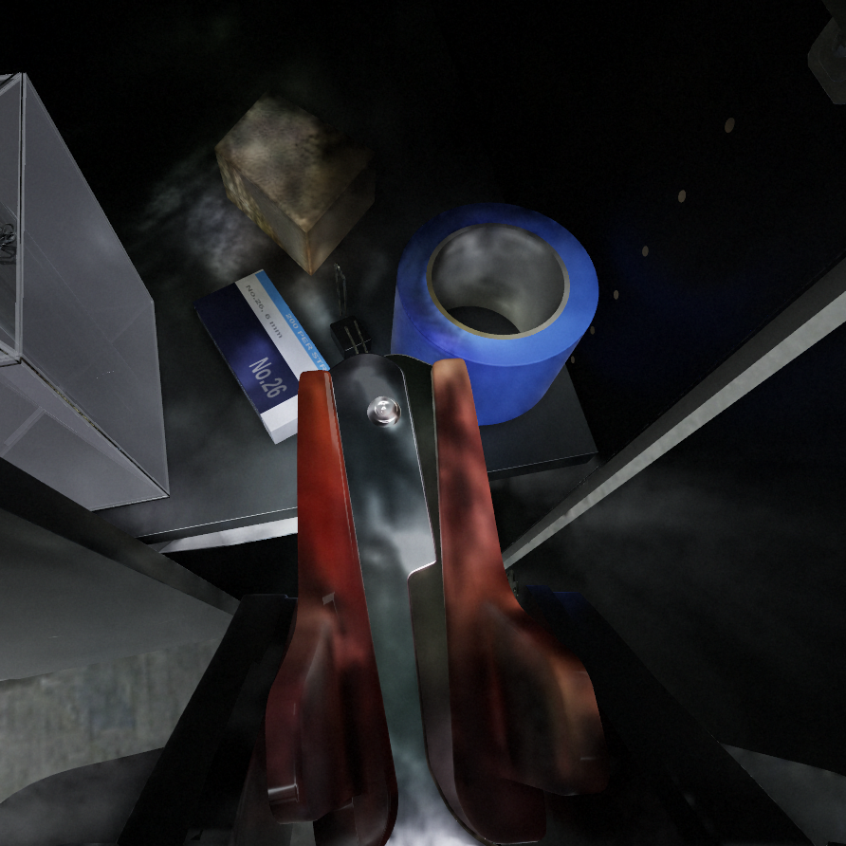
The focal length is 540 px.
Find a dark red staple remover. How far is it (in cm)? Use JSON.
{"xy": [389, 578], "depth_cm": 5.9}
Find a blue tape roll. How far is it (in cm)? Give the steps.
Pixel: (502, 241)
Edges: (404, 248), (567, 357)
Size in the image = √((567 - 404)² + (357 - 248)²) = 196 px
Actual size ≈ 11.1 cm
Distance = focal length × actual size / size in the image = 540 × 11.1 / 196 = 30.6 cm
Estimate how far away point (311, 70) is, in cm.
46.3
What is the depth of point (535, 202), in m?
0.372
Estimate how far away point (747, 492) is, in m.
0.227
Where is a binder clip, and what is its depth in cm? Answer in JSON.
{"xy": [343, 334], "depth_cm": 35.8}
